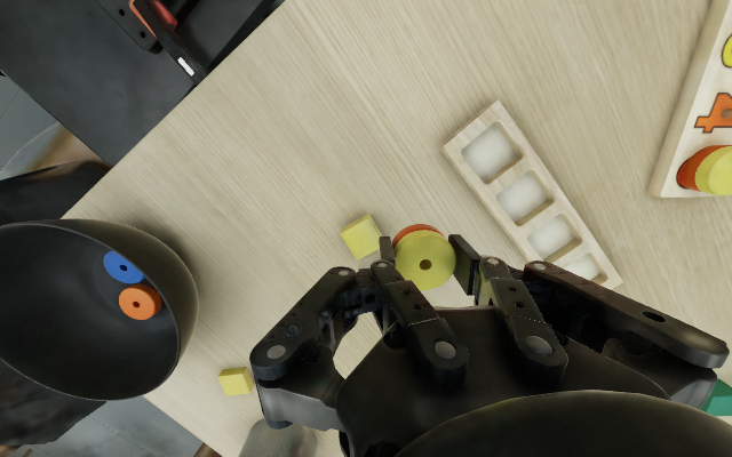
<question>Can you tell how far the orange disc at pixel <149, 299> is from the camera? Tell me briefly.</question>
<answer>Close to 26.1 centimeters.</answer>
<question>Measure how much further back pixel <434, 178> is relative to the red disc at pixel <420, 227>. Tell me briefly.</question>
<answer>About 7.8 centimeters further away.</answer>
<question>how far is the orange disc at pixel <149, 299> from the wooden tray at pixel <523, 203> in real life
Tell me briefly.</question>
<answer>~37.4 centimeters</answer>
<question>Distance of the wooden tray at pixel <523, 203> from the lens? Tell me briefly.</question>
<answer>23.5 centimeters.</answer>
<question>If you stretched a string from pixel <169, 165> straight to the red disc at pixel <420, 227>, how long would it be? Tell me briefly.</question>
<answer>Somewhere around 23.0 centimeters.</answer>
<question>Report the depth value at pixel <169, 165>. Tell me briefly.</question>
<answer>I'd say 23.3 centimeters.</answer>
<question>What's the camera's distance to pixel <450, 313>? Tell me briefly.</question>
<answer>Estimated at 9.3 centimeters.</answer>
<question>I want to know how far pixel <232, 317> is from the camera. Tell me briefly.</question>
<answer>That's 28.4 centimeters.</answer>
